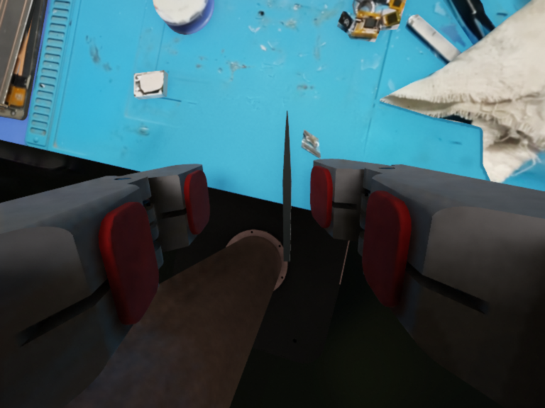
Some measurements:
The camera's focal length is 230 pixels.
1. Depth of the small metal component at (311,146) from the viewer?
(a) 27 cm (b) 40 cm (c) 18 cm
(c)
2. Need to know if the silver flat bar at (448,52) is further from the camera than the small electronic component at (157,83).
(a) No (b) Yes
(a)
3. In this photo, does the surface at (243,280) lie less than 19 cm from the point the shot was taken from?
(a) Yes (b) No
(b)
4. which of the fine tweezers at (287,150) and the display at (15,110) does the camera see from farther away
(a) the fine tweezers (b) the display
(b)
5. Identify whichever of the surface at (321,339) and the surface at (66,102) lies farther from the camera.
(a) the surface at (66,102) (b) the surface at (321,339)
(b)
